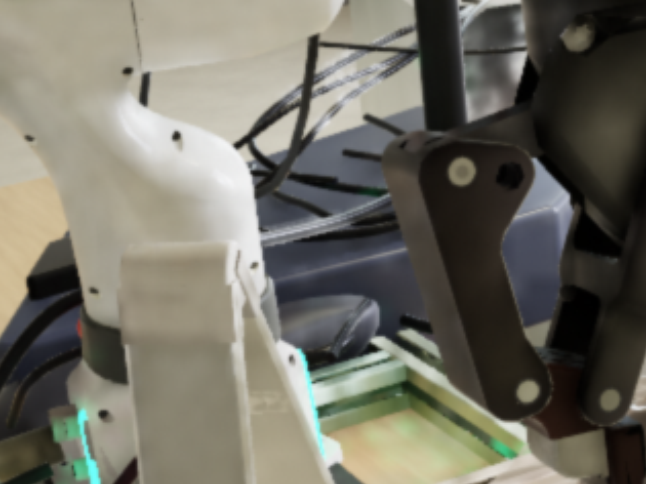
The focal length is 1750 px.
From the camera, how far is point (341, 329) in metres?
1.286

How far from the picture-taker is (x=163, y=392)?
508 mm

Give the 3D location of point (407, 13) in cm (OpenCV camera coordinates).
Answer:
(10.4, -28.3, 218.8)

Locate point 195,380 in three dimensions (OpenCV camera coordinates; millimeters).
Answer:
(-37, 40, 504)

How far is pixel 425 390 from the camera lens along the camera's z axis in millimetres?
1296

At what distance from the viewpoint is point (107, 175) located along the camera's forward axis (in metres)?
0.981

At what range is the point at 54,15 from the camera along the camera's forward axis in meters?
0.945

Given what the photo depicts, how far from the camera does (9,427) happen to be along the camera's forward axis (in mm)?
1190

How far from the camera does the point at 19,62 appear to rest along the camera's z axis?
0.954 meters

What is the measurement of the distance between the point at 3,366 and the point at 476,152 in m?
0.792

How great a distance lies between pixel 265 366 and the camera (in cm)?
54.4

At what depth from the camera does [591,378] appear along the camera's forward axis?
357mm

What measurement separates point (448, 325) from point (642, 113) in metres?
0.058

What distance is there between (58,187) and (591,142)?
69.2 centimetres

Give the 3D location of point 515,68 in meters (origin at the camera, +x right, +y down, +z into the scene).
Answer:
(0.223, -0.200, 2.036)

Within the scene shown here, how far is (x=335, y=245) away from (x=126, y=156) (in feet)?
1.445
